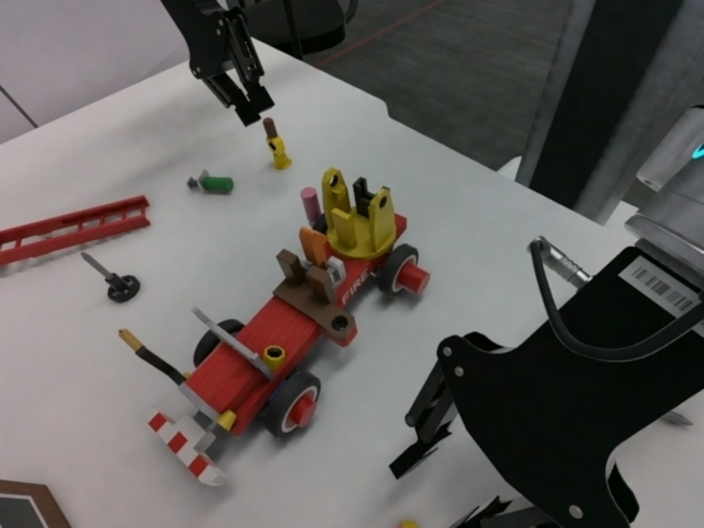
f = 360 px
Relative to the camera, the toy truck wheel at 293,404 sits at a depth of 24 centimetres.
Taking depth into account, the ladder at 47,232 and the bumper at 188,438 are 35 centimetres apart.
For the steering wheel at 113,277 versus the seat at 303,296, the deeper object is the steering wheel.
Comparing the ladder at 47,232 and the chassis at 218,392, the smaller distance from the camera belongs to the chassis.
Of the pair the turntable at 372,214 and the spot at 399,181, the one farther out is the spot at 399,181.
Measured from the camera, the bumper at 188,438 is 23 centimetres away.
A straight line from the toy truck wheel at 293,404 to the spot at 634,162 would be 64 centimetres long.
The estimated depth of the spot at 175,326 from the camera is 33 centimetres.
